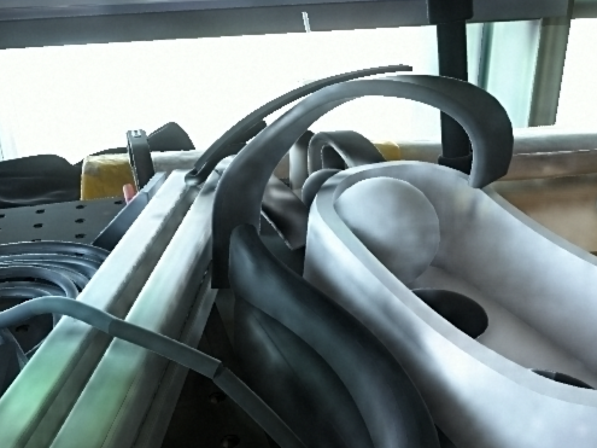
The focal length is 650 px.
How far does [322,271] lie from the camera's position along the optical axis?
0.257 m

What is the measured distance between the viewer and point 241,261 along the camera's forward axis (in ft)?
0.864

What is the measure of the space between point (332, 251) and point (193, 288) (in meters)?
0.062

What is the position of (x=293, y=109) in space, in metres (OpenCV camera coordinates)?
(-0.002, -0.049, 0.279)

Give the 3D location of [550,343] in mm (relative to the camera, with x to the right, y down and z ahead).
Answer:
(95, 45, 247)

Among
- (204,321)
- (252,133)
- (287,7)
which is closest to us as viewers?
(204,321)

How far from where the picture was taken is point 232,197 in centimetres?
29.0

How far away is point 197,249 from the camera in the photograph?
282 millimetres

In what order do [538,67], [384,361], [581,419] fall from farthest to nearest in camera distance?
[538,67], [384,361], [581,419]

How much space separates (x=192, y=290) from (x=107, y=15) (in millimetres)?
788

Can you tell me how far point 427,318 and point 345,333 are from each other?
28 millimetres

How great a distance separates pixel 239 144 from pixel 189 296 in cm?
12.0

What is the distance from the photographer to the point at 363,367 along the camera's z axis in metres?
0.195

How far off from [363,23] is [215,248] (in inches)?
32.62

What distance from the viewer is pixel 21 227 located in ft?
1.327

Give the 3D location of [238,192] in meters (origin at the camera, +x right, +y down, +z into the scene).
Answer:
(-0.027, -0.014, 0.291)

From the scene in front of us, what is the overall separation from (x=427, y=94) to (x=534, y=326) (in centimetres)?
10.0

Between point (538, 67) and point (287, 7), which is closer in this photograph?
point (287, 7)

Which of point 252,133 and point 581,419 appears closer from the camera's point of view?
point 581,419

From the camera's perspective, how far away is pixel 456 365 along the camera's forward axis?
7.14 inches

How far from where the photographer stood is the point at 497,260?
0.275 meters

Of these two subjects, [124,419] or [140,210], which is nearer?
[124,419]

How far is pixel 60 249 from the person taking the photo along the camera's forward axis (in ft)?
1.126
